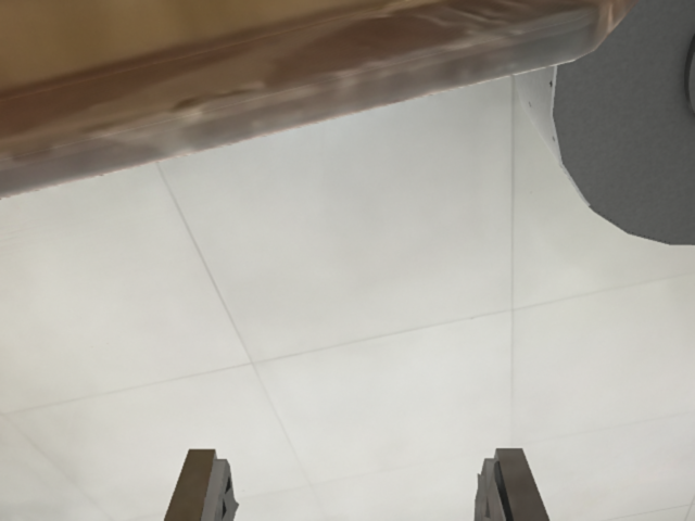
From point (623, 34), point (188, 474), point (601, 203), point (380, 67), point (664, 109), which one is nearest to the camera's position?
point (188, 474)

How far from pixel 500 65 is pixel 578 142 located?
0.587m

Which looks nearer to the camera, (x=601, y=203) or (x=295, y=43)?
(x=295, y=43)

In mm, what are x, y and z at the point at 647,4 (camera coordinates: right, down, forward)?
(285, -243, 573)

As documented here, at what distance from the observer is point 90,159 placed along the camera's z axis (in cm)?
13.8

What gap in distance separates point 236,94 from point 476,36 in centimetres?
5.5

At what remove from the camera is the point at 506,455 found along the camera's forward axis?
0.324ft

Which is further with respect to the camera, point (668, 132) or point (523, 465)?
point (668, 132)

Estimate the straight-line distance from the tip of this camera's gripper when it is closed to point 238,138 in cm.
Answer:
7.9

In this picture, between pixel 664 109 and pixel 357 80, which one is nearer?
pixel 357 80

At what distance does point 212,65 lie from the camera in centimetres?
15.2

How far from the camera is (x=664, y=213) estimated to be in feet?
2.462

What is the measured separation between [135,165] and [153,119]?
0.038 feet

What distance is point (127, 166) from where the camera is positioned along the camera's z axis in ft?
0.459

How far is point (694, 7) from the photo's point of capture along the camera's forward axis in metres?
0.579

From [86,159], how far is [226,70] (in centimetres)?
3.9

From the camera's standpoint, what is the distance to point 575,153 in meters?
0.678

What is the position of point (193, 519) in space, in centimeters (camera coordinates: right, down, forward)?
(-2.3, 3.8, 8.9)

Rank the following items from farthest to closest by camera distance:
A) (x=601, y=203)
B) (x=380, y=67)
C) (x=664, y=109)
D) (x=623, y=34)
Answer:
(x=601, y=203) → (x=664, y=109) → (x=623, y=34) → (x=380, y=67)

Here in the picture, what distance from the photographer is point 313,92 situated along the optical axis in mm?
133

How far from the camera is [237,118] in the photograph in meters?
0.135

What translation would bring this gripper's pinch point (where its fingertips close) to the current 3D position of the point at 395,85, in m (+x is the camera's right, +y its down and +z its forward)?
(0.009, -0.077, 0.030)

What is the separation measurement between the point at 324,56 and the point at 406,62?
0.021m

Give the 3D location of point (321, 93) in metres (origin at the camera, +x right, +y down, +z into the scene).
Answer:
(-0.006, -0.037, 0.133)

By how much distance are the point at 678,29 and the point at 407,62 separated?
1.923 feet

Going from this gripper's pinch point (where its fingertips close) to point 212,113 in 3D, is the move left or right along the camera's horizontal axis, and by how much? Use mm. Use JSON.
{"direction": "left", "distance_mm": 31}
